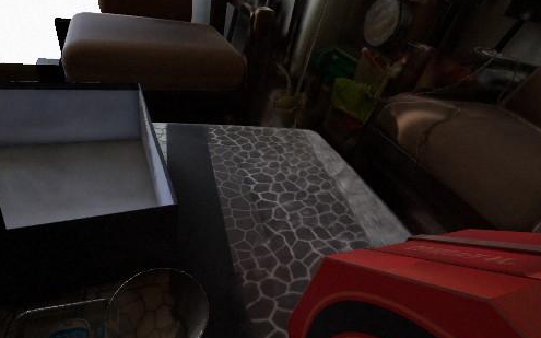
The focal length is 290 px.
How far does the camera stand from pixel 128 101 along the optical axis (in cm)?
52.7

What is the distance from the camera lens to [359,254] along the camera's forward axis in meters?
0.211

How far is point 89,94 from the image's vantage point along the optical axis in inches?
19.25

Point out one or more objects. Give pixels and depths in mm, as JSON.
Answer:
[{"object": "seat cushion", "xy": [173, 48], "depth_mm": 949}, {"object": "clear cup", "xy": [176, 319], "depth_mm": 309}]

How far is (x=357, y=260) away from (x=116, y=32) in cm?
108.1

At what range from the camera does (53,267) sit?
274 mm

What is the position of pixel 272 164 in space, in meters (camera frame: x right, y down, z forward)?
(0.001, -0.007, 0.621)

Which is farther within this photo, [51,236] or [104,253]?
[104,253]

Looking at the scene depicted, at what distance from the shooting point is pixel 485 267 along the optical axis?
16.4 cm

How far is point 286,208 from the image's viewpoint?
51.9cm

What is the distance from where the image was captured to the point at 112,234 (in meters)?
0.284

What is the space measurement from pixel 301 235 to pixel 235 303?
166 millimetres

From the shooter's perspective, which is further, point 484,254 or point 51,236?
point 51,236

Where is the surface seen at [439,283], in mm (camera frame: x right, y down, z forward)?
(78, 54, 139)

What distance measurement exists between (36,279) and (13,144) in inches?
13.20

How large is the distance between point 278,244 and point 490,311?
13.45 inches

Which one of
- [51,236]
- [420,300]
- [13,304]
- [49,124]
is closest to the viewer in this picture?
[420,300]

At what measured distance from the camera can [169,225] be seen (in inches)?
12.42
